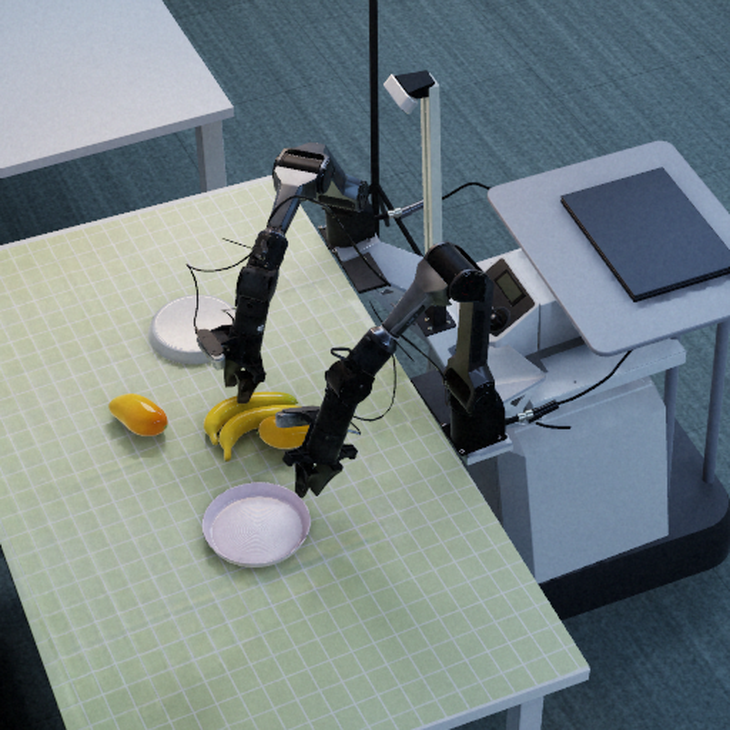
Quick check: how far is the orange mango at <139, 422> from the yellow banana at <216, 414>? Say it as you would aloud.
fourteen centimetres

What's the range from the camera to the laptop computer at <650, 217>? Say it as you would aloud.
three hundred sixty centimetres

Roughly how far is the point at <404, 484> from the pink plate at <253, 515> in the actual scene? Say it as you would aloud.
twenty-seven centimetres

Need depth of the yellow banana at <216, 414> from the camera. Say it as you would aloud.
three hundred twenty-nine centimetres

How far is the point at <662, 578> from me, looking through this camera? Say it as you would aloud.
three hundred ninety centimetres

